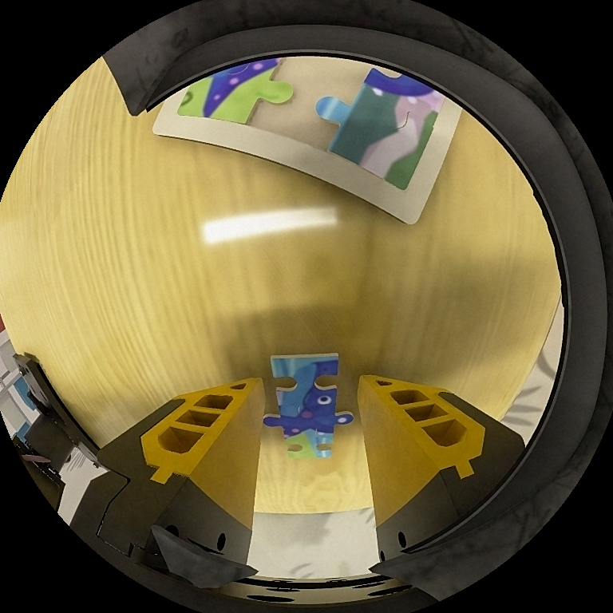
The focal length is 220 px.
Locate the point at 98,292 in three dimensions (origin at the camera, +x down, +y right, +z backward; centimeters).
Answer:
(-0.7, -10.5, -7.8)

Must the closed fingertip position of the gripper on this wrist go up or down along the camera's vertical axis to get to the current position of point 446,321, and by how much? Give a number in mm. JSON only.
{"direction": "up", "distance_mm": 29}

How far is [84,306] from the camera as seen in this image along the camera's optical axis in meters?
0.081

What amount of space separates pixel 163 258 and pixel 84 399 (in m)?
0.185

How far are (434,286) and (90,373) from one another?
0.217m

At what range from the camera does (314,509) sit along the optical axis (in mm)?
191

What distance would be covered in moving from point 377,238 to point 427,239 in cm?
2.0

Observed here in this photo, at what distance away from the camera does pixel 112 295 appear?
7.9cm

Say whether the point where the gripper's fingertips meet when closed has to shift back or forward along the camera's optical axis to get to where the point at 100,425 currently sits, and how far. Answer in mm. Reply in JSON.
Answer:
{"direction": "forward", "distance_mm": 40}

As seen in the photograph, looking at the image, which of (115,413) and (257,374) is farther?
(115,413)

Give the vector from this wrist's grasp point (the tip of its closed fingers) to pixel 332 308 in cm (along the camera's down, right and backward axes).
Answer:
(-3.5, 0.8, 1.0)

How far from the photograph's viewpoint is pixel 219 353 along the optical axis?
91 mm

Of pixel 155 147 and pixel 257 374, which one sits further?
pixel 257 374

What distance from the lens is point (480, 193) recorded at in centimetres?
6.3

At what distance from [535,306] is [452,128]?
113 millimetres

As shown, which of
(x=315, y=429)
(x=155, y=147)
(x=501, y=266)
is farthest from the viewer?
(x=315, y=429)

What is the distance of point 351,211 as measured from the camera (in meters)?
0.069

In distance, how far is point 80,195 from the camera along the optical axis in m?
0.057

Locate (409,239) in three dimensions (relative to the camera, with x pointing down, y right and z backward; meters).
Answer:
(-0.024, 0.037, -0.072)

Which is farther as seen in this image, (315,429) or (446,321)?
(315,429)

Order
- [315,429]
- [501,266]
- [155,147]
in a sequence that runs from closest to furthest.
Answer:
1. [155,147]
2. [501,266]
3. [315,429]

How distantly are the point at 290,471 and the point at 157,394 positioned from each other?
0.111 metres

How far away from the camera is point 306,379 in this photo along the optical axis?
0.307 ft

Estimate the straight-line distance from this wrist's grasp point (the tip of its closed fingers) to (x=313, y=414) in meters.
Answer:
0.022

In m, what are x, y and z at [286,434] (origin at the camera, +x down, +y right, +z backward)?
(0.072, -0.011, -0.111)

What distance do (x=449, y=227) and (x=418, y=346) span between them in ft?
0.174

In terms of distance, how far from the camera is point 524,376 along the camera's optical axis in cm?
10.9
